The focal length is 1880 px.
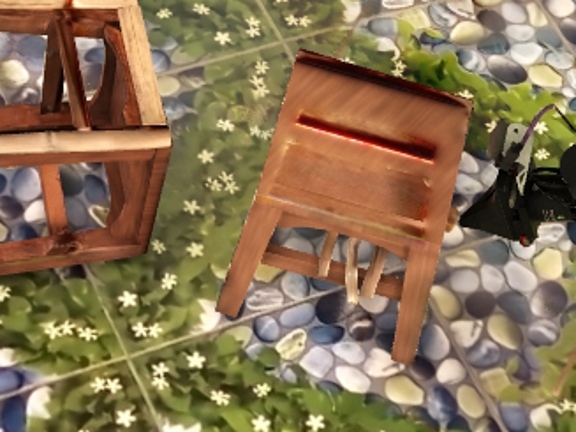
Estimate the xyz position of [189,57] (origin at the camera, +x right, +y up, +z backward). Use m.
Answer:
(-0.136, 0.218, -2.590)

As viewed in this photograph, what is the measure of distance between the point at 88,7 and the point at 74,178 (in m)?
0.255

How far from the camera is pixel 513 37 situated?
2.699 meters

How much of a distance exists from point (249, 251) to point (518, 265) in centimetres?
41.3

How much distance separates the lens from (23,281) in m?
2.342

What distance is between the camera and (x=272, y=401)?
2296mm

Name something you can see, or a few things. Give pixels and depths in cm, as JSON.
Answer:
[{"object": "stool", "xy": [333, 122], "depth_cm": 223.3}]

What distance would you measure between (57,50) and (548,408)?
29.88 inches

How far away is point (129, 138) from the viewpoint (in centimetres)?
219.0

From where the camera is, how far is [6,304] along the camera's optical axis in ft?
7.609

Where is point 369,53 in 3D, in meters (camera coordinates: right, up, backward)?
(0.114, 0.228, -2.641)

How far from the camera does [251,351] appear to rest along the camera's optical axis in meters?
2.332

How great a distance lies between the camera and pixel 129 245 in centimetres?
235.9

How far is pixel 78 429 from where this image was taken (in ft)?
7.333
